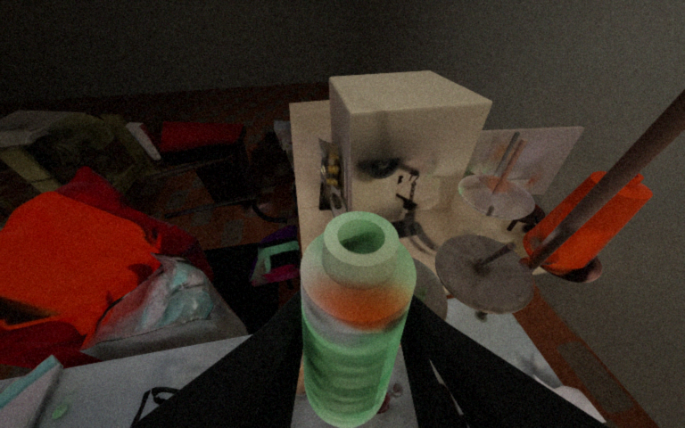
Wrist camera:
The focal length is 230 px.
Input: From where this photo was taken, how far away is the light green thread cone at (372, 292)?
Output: 7 cm
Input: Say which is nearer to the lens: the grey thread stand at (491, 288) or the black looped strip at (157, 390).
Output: the grey thread stand
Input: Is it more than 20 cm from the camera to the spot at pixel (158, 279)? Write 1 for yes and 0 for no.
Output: 1
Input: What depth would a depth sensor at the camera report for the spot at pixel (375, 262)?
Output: 6 cm
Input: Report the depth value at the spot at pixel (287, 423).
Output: 8 cm
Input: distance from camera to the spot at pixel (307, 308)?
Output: 8 cm
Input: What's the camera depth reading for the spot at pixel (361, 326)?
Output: 7 cm
